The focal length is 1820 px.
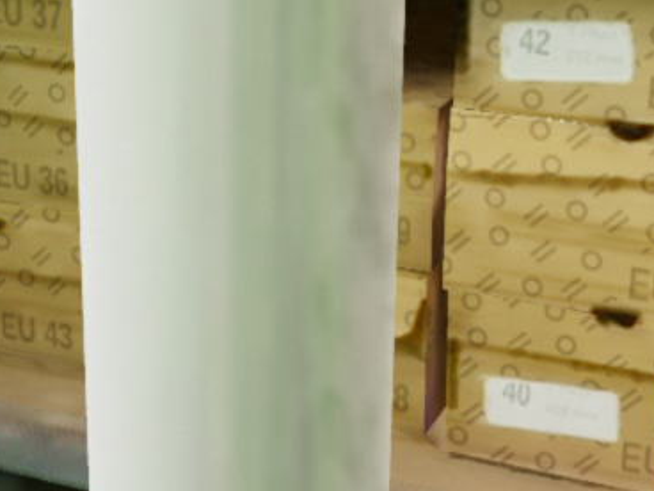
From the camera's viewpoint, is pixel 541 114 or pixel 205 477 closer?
pixel 205 477

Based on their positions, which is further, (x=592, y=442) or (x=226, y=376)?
(x=592, y=442)

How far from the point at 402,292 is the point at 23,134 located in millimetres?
240

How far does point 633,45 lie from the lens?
876 mm

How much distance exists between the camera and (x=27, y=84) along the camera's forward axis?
1.028 metres

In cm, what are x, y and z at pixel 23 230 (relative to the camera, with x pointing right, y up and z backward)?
(-17.8, 0.9, -106.4)

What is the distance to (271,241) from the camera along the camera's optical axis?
7.9 centimetres

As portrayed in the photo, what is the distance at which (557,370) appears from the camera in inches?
37.16

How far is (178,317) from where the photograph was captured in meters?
0.080

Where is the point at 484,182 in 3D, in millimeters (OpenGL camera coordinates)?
(80, 32, -933)

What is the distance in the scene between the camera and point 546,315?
0.939 m

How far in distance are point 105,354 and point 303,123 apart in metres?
0.015

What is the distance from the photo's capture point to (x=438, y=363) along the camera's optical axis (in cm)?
101.5

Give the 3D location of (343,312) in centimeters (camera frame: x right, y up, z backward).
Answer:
(0.1, -0.3, -8.2)

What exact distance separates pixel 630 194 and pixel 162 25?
84.0 centimetres

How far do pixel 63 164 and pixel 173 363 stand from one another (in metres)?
0.970

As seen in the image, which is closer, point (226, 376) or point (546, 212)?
point (226, 376)

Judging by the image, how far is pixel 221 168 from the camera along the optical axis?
77 mm

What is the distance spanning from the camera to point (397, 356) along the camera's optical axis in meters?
0.996
